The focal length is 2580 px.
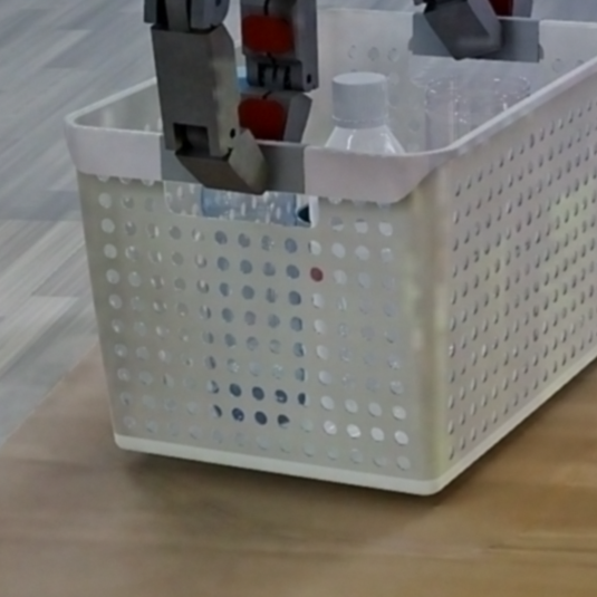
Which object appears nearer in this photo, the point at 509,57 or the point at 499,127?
the point at 499,127

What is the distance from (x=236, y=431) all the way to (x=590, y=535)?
0.743 ft

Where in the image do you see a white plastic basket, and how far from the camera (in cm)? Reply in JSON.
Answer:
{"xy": [455, 422], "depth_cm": 151.0}

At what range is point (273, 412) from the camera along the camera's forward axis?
60.12 inches

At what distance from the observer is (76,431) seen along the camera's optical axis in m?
1.654

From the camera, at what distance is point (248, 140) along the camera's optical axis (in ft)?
4.690

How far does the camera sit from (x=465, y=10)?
1.714 meters

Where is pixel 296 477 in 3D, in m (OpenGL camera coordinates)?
(-0.001, -0.108, -1.563)

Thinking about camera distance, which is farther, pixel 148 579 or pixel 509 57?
pixel 509 57

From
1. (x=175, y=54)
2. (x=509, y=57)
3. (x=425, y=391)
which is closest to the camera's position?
(x=175, y=54)

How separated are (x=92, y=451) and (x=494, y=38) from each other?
0.393m

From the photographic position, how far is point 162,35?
54.43 inches

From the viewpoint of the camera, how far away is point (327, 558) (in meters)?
1.446

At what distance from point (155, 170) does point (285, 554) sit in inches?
9.24

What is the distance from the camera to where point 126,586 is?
1.422 metres

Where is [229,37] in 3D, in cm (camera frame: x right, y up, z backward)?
(-3.7, 14.1, -139.1)

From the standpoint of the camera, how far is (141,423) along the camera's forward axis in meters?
1.577

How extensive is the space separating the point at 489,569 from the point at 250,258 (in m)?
0.230
